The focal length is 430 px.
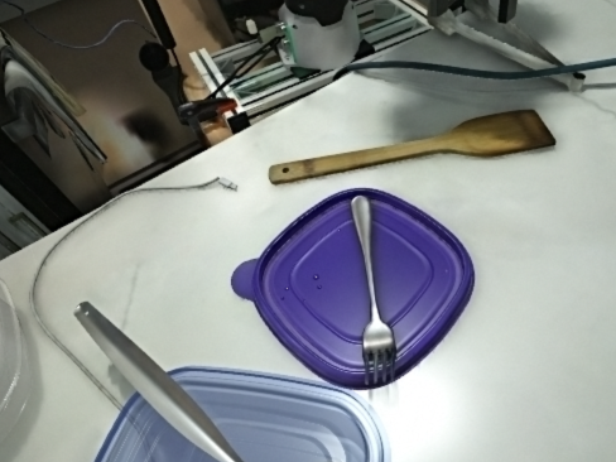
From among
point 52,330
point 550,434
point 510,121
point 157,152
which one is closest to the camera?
point 550,434

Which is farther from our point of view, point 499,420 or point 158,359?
point 158,359

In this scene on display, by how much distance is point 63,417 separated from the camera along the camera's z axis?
349 millimetres

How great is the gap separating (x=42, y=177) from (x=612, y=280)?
3.382 ft

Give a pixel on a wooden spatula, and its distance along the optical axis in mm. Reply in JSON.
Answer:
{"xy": [496, 131], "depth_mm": 435}

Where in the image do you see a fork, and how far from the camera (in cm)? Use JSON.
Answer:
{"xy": [361, 208], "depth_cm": 40.4}

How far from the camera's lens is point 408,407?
11.90 inches

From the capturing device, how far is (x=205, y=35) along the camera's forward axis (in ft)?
3.52

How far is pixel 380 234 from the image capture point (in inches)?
15.40

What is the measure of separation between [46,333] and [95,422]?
0.341ft

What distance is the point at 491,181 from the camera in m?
0.41

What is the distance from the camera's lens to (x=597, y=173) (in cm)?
38.7

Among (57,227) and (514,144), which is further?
(57,227)

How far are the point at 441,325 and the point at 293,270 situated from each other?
13.5 centimetres

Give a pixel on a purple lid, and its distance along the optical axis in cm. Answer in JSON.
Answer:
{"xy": [317, 249], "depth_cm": 39.4}

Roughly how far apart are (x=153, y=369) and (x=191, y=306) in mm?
121

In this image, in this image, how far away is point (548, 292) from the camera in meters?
0.33

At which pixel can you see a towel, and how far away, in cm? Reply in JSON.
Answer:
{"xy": [24, 78], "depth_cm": 96.5}

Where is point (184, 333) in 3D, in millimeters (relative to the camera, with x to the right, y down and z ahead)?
(-101, 85, 371)

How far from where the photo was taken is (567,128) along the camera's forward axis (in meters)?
0.43

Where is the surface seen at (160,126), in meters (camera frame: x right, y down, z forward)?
(-0.709, -0.509, 2.123)
